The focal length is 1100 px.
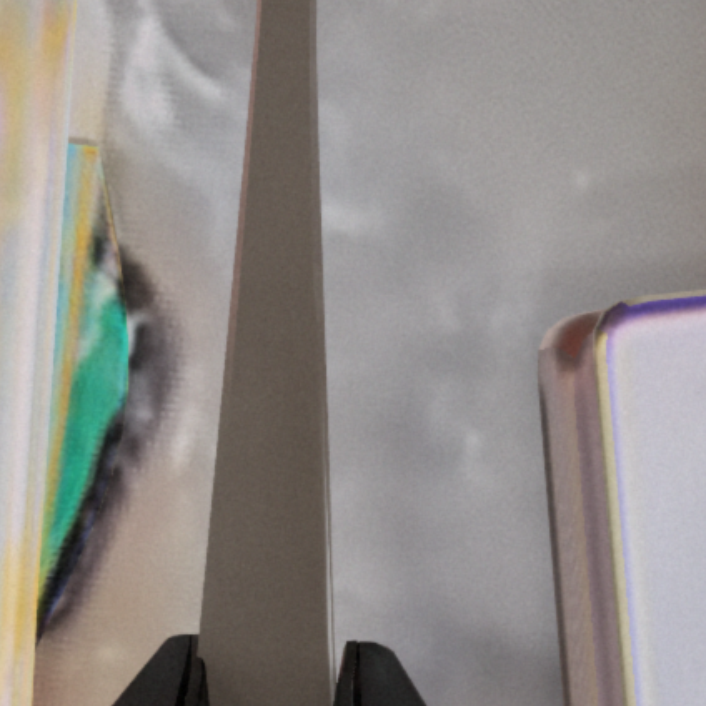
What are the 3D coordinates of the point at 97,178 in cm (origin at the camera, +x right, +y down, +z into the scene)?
(-7.0, -4.7, 30.6)

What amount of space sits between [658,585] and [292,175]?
0.729ft

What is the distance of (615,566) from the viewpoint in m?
0.284

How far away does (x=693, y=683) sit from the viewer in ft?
0.929

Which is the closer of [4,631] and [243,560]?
[243,560]

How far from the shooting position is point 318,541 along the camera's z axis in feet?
0.293

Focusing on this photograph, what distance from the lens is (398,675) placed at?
0.294 ft

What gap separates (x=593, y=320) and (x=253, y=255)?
217mm

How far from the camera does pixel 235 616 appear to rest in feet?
0.293

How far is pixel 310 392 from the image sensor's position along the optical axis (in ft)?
0.295

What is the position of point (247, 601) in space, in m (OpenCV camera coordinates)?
(-0.009, 0.020, 0.089)

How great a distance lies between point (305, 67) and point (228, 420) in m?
0.029

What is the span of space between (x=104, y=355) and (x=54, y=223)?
0.402 feet

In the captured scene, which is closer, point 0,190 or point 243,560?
point 243,560

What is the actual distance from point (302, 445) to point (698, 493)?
0.217 m

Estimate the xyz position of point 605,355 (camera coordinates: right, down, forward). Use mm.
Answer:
(64, 1, 283)

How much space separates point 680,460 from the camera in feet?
0.931

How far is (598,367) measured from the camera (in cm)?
28.4

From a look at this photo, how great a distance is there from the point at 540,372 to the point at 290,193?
23.2cm

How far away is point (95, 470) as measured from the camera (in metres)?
0.305
